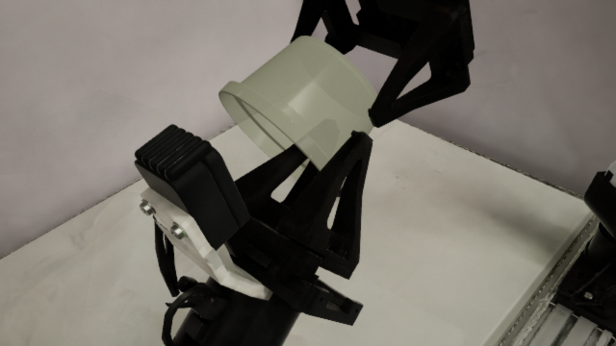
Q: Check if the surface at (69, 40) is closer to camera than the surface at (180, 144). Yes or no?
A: No
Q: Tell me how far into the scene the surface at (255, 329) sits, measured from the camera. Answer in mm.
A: 243
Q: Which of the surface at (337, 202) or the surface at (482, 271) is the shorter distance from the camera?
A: surface at (482, 271)
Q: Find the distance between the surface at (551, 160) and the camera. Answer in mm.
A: 873
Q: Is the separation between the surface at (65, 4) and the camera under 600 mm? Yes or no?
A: No
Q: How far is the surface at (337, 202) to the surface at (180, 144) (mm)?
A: 672
